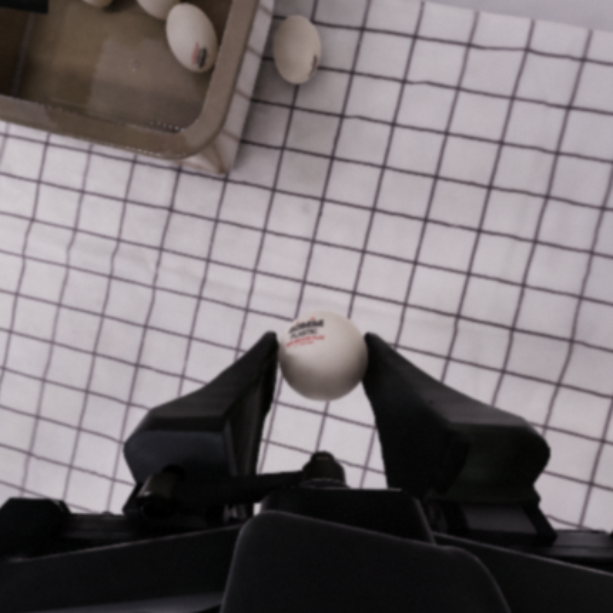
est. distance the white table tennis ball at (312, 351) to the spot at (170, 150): 14.8 centimetres
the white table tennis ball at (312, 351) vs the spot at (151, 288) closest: the white table tennis ball at (312, 351)
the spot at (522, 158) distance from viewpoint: 22.2 centimetres
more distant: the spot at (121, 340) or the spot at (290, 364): the spot at (121, 340)
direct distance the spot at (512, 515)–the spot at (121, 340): 29.8 centimetres
